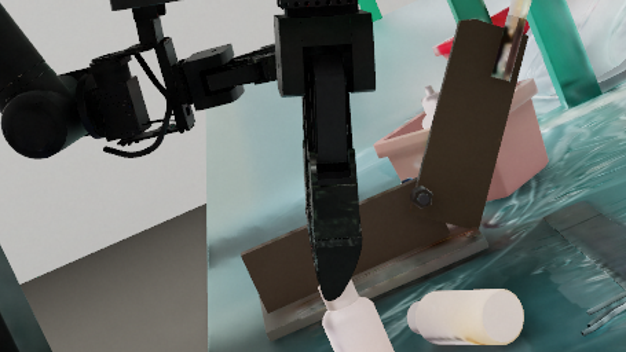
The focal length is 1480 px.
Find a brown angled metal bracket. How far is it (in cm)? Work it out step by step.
Location: (432, 239)
Opposite edges: (413, 280), (463, 19)
Span in pixels = sqrt((463 - 413)^2 + (280 - 19)^2) = 266 px
Real span ≈ 22.4 cm
Distance from the camera = focal length * real span / span in pixels = 1480 * 22.4 / 266 = 124.6 cm
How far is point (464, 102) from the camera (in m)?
1.252
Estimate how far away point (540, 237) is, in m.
1.191
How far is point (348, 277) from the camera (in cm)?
88.7
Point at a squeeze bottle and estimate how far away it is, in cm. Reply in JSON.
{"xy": [350, 323], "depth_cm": 90.2}
